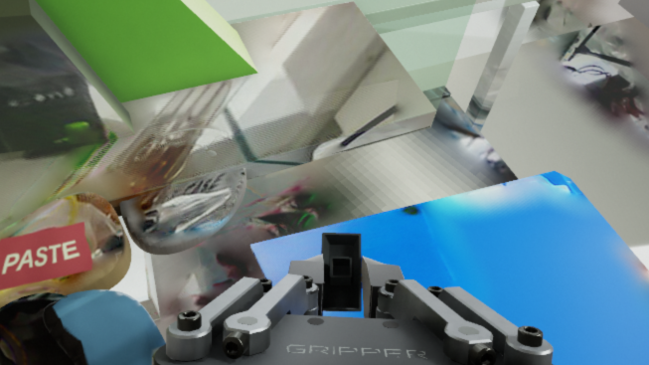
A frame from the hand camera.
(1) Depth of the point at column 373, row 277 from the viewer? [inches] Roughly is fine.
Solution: 7
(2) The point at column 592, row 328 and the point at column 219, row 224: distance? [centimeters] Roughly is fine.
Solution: 28
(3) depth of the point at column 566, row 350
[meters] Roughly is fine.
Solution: 0.36
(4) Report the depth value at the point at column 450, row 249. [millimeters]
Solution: 404
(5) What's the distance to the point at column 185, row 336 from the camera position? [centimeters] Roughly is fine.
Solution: 11
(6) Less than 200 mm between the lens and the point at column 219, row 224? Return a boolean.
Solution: false
